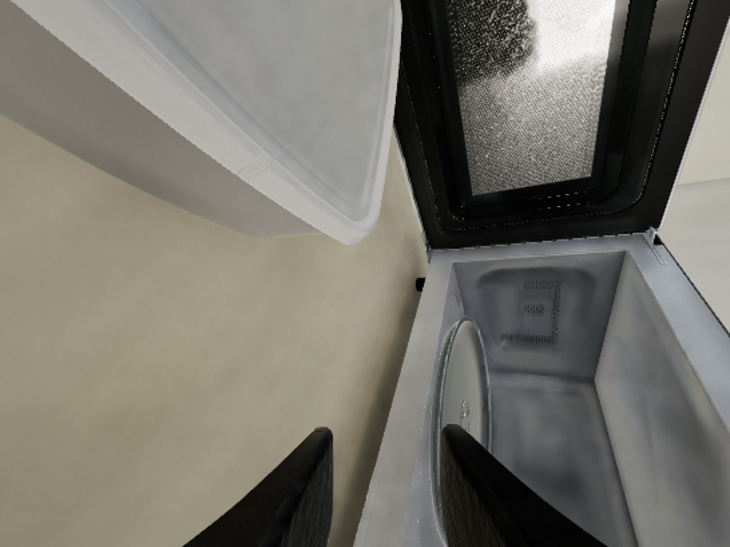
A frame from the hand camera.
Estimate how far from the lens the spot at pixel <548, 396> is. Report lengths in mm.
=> 405 mm
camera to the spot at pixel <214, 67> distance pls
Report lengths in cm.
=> 6.5 cm
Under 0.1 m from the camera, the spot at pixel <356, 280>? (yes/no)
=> no
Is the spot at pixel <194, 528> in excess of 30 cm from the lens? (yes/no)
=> no
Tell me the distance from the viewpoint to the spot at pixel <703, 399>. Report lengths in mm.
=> 153 mm
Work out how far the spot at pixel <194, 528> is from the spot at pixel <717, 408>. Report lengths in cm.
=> 28.1 cm
